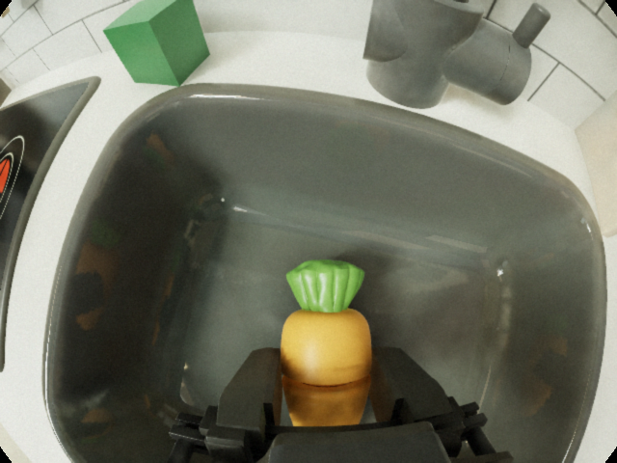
How far away does the green block located at (x=166, y=43) sit from the point where this was shot, in centimeters? No need to be exact. Digits only. Answer: 8
Would you say the point at (x=488, y=397) is behind the tap lever located at (x=523, y=38), depth-wise, from the camera's view? Answer: yep
What is the true 3D distance from the tap lever located at (x=523, y=38) to the point at (x=235, y=236), in centimeters? No need to be exact. Digits only. Answer: 16
